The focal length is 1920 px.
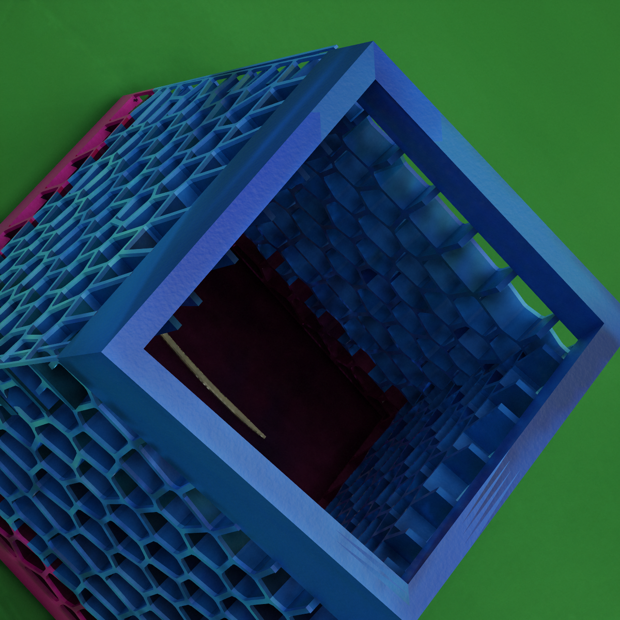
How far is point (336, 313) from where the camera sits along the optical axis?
1.852ft

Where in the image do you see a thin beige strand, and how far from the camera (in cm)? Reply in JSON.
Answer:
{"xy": [180, 355], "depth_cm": 57.8}

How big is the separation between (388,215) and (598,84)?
0.716 feet

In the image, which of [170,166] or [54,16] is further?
[54,16]

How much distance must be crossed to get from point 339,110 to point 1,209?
0.18m

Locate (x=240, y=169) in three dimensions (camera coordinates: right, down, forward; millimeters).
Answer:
(-16, -31, 426)

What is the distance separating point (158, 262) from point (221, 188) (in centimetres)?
2.4

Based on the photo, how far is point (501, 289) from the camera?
461 mm

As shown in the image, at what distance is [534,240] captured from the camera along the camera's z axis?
0.44 m

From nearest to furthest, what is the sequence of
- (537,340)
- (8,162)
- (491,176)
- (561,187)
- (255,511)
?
(255,511), (491,176), (537,340), (8,162), (561,187)

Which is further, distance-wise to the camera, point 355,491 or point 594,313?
point 355,491

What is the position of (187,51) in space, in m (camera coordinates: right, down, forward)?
(-0.039, -0.083, 0.615)

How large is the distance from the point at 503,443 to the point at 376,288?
0.309ft

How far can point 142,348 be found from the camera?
393mm

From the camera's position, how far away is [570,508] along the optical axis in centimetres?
62.8

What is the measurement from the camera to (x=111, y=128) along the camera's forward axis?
58.0 centimetres

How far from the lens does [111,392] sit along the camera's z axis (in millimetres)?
404

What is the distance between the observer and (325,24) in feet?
2.10
